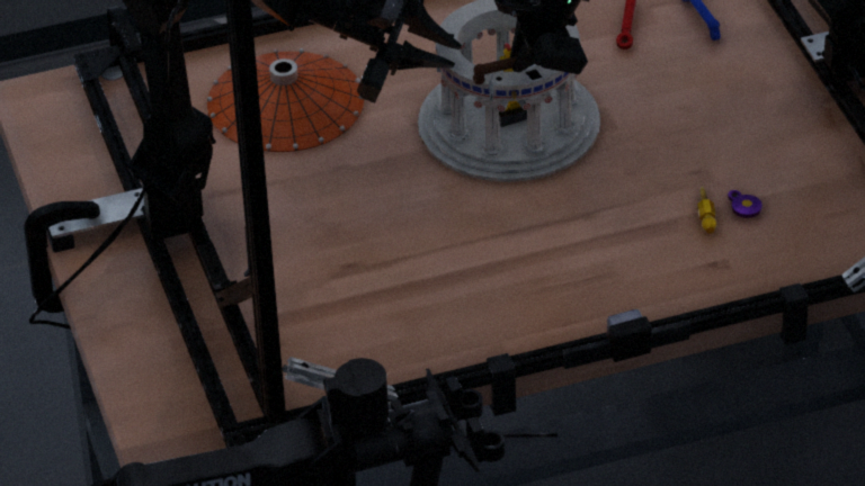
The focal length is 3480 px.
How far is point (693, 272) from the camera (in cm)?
428.7
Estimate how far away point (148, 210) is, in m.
4.31
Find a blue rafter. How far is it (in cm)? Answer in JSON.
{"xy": [707, 15], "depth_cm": 462.9}
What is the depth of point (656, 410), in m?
4.86
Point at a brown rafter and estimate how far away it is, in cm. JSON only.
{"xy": [485, 66], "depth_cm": 432.3}
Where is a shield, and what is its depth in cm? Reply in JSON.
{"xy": [750, 208], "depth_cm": 435.8}
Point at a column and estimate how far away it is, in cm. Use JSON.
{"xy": [532, 141], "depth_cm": 442.7}
